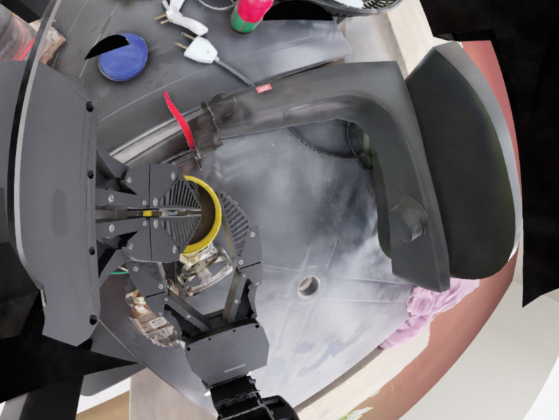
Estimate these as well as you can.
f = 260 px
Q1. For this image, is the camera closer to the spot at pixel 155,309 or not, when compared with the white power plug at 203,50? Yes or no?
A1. yes

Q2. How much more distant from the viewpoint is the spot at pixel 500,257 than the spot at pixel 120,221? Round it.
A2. 7 centimetres, approximately.

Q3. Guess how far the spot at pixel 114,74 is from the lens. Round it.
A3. Around 26 centimetres.

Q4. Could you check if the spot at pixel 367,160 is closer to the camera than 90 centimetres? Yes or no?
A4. yes

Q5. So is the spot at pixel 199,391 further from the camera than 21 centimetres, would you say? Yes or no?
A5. yes

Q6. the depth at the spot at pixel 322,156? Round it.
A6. Maybe 43 centimetres.

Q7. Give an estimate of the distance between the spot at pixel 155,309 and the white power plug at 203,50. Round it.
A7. approx 32 centimetres

